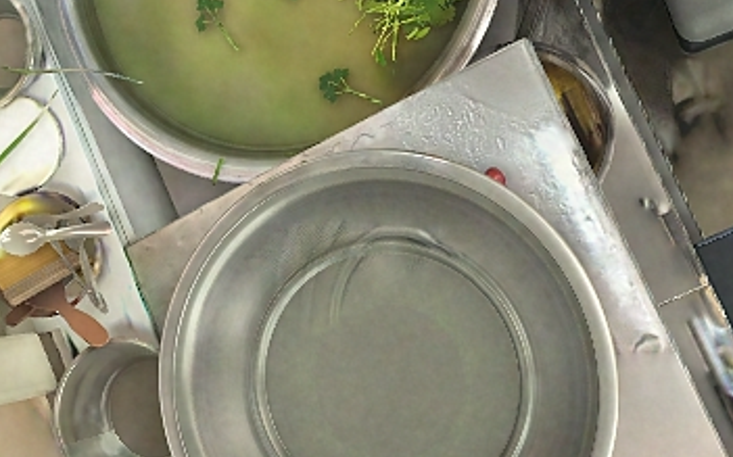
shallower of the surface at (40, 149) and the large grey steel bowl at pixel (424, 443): the large grey steel bowl at pixel (424, 443)
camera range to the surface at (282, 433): 1.6 m
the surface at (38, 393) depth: 1.8 m
